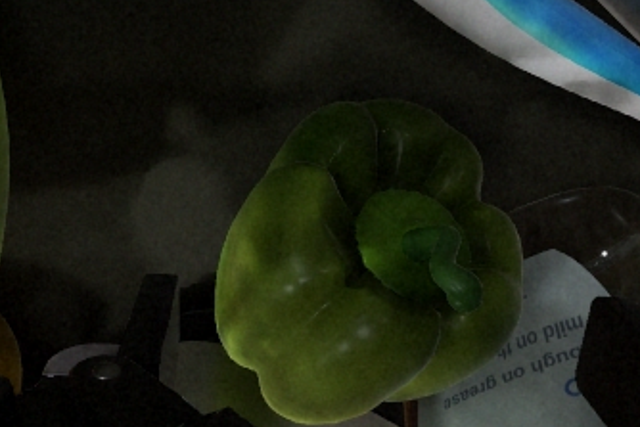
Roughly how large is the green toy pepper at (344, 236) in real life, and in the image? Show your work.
True size: about 7.5 cm
Opposite edges: (293, 131), (422, 396)
Size in pixels = sqrt((422 - 293)^2 + (396 - 131)^2) = 295 px
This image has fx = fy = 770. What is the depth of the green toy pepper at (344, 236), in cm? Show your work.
Distance from the camera = focal length * true size / size in pixels = 770 * 7.5 / 295 = 19.6 cm
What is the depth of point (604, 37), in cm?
17.6
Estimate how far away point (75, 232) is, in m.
0.263
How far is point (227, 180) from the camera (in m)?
0.240
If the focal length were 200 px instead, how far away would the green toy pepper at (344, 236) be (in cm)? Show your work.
Distance from the camera = focal length * true size / size in pixels = 200 * 7.5 / 295 = 5.1 cm
